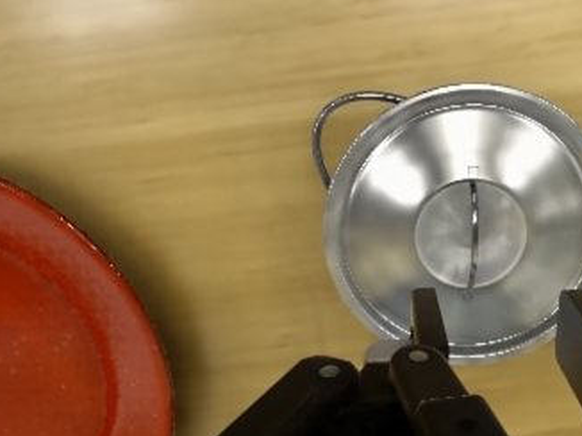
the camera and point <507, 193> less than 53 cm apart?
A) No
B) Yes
B
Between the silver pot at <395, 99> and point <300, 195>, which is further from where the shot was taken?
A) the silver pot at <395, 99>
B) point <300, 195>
B
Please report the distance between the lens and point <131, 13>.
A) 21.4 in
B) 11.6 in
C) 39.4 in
B
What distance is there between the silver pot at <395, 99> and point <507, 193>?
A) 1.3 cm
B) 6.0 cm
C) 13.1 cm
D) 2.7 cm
B
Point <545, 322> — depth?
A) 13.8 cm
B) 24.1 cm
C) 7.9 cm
B
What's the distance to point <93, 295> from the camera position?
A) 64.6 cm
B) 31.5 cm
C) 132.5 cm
B
